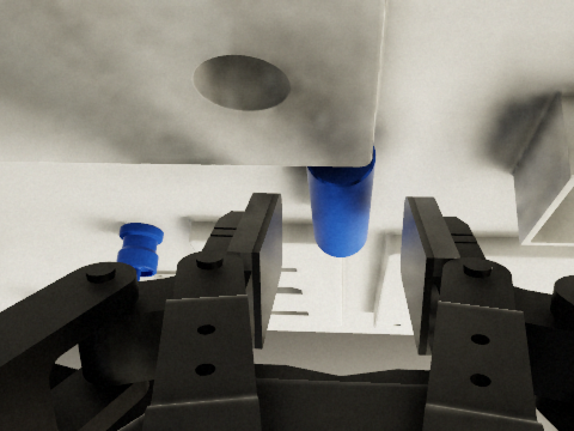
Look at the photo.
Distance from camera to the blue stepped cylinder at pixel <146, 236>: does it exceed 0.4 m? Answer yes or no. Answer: no
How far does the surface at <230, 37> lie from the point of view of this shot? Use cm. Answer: 9.9 cm
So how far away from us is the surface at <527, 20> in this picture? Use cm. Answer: 11.1 cm
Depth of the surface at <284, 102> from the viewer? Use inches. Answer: 4.5 in
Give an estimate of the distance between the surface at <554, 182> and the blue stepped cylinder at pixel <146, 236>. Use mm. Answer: 133 mm
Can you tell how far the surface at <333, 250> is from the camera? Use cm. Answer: 18.0 cm
